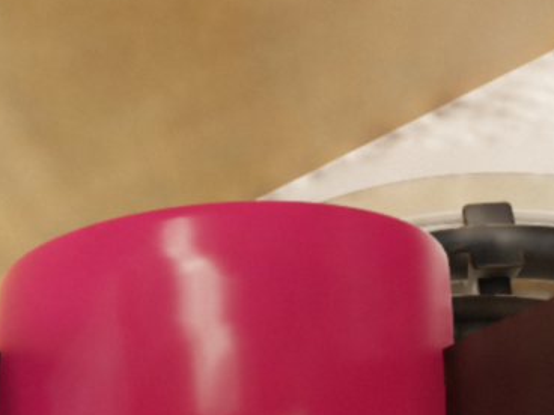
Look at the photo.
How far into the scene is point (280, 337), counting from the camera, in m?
around 0.065 m
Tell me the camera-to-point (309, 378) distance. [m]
around 0.064 m
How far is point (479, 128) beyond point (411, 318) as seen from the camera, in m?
around 0.087 m
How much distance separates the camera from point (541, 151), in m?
around 0.154 m
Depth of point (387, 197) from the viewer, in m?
around 0.138 m
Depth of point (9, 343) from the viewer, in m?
around 0.072 m
